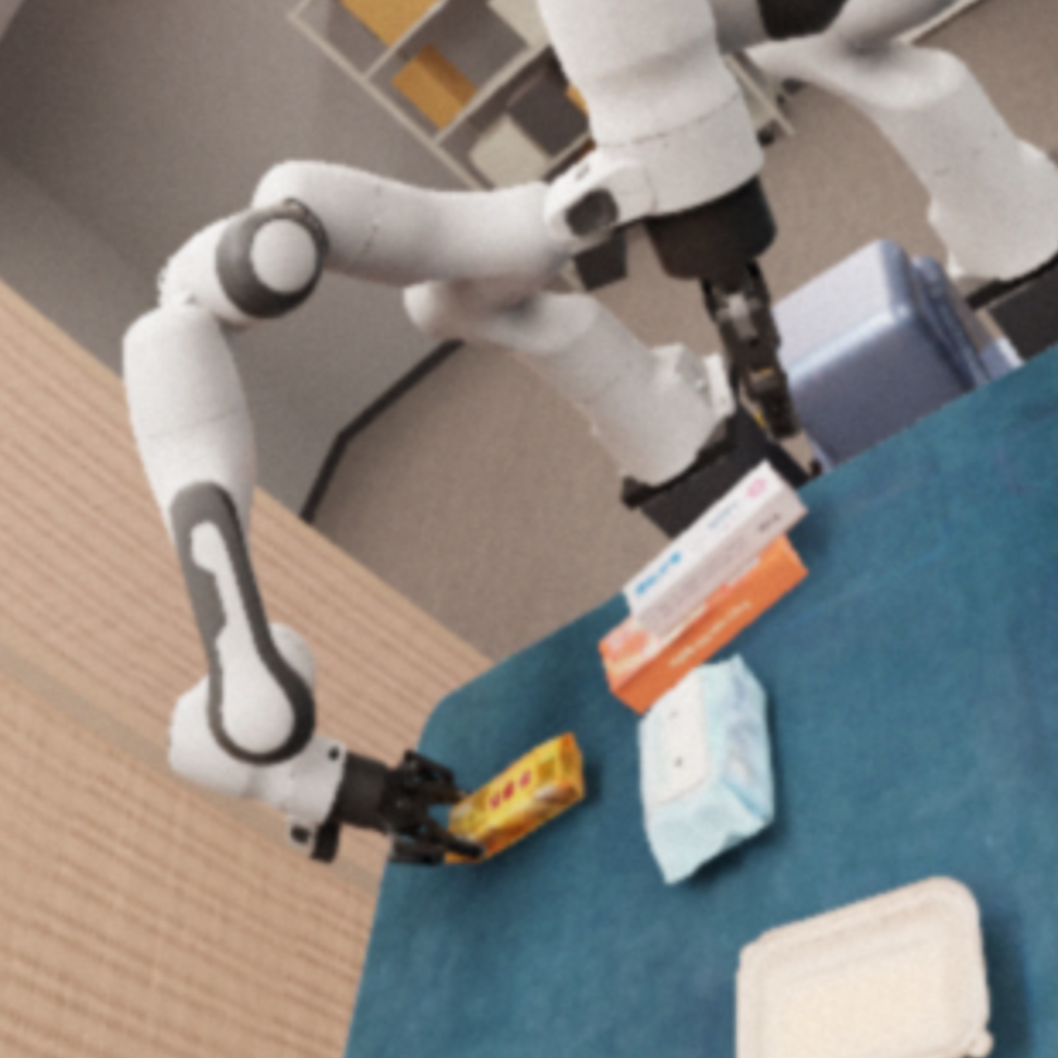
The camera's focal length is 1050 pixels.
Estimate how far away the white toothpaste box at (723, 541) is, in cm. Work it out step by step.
True span ≈ 19.5 cm
Opposite edges: (636, 619), (787, 485)
Span in pixels = √((787 - 636)² + (619 - 485)²) = 202 px
Distance = focal length × true span / span in pixels = 1050 × 19.5 / 202 = 101.4 cm
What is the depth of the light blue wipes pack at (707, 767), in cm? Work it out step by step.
True span ≈ 11.0 cm
Opposite edges: (640, 776), (769, 760)
Span in pixels = √((769 - 640)² + (776 - 760)²) = 130 px
Distance = focal length × true span / span in pixels = 1050 × 11.0 / 130 = 88.8 cm
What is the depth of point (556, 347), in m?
1.168
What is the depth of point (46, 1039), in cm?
106.9
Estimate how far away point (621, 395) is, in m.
1.215
